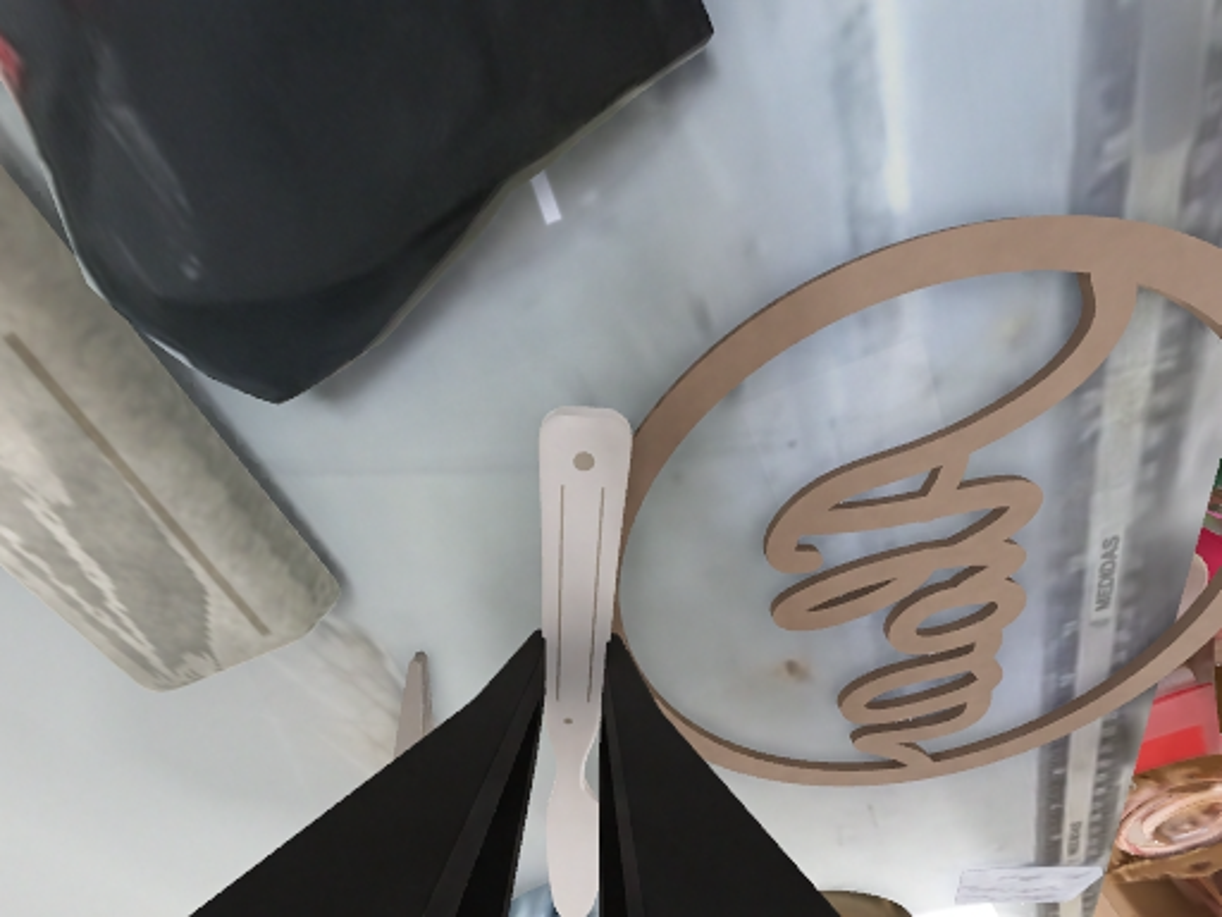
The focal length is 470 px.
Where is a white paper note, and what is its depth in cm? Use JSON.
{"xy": [1017, 879], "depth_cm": 20.7}
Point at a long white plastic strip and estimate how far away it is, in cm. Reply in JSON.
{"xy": [590, 454], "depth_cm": 8.0}
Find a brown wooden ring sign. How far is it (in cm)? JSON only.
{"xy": [1111, 261], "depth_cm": 9.1}
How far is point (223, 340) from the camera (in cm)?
8.3
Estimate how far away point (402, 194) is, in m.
0.071
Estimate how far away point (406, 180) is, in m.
0.070
